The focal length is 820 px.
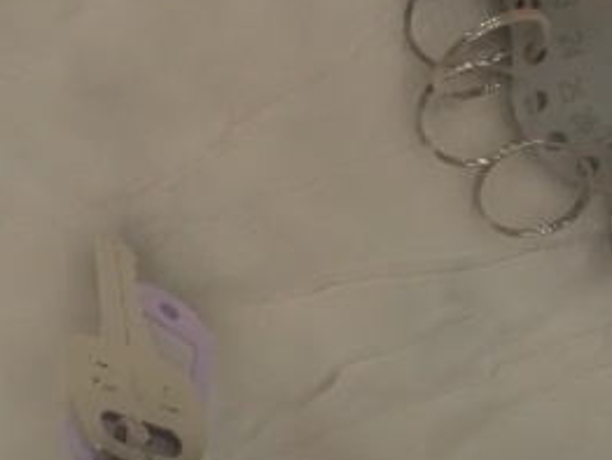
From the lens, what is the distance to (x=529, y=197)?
18.0 cm

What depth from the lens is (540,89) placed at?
16.5 centimetres

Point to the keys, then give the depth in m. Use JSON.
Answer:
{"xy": [129, 381], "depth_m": 0.124}

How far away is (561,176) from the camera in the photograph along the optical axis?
17.5 cm

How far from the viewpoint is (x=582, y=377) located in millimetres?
203

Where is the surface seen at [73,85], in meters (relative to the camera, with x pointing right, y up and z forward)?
(-0.046, 0.029, 0.155)

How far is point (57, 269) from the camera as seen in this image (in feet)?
0.571

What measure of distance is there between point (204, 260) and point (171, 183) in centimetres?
1.9

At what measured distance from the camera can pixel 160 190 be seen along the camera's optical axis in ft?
0.552

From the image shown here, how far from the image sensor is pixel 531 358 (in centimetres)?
19.9

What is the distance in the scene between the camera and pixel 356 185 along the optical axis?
0.173m

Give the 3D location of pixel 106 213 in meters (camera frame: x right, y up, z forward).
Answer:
(-0.042, 0.003, 0.169)
